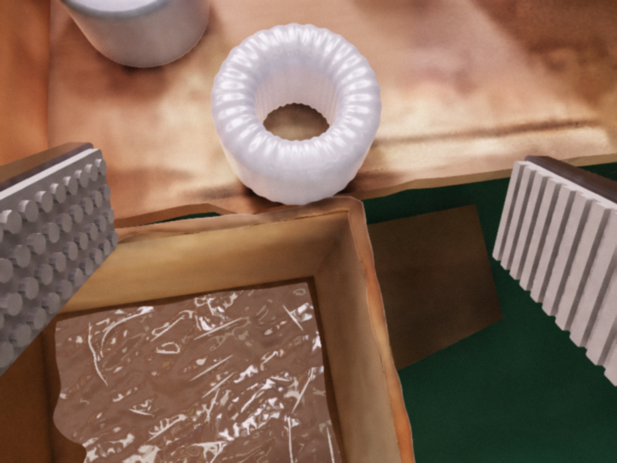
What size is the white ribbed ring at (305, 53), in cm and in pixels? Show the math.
Actual size ≈ 6.8 cm
Edges: (271, 29), (327, 197)
Size in pixels = √((327 − 271)² + (197 − 29)²) = 177 px
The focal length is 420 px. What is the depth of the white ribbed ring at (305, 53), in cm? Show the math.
Distance = focal length × actual size / size in pixels = 420 × 6.8 / 177 = 16.1 cm
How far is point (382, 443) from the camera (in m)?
0.20
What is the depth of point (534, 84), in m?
0.21
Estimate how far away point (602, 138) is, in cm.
20.2
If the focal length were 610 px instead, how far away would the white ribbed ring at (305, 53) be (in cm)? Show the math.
Distance = focal length × actual size / size in pixels = 610 × 6.8 / 177 = 23.4 cm
